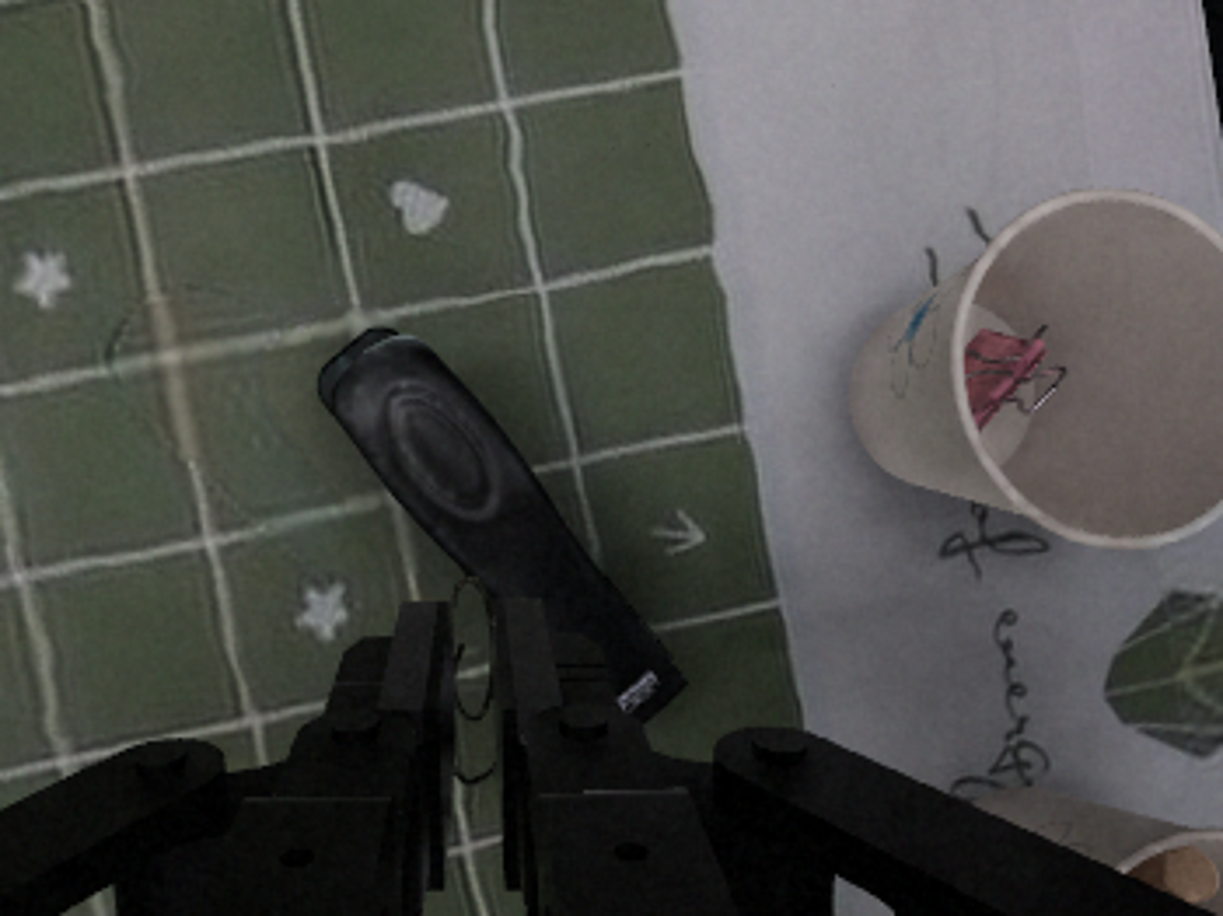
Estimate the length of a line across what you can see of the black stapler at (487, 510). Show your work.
Physical size ≈ 12.2 cm
Edges: (349, 344), (656, 713)
Size in pixels = √((656 - 349)² + (713 - 344)²) = 480 px
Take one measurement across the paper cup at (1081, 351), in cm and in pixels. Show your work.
Physical size ≈ 7.2 cm
Edges: (1023, 513), (1139, 193)
Size in pixels = √((1139 - 1023)² + (513 - 193)²) = 340 px
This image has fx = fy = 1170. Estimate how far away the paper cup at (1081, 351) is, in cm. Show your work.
Distance from the camera = focal length · physical size / size in pixels = 1170 · 7.2 / 340 = 24.8 cm
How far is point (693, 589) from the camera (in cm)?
32.4
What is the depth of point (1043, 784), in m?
0.337
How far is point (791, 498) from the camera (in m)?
0.325
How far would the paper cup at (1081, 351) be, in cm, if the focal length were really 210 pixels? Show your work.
Distance from the camera = focal length · physical size / size in pixels = 210 · 7.2 / 340 = 4.4 cm
